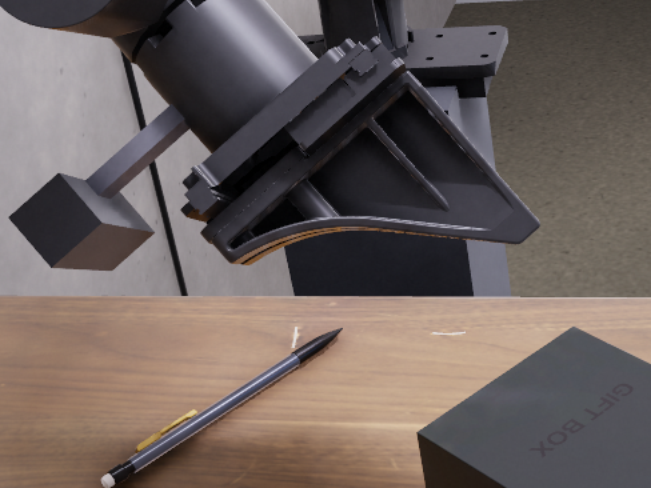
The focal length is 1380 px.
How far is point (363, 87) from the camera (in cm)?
51.8
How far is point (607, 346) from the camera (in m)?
0.556
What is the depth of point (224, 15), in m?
0.533
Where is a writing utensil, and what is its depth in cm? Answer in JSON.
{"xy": [136, 460], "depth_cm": 65.2}
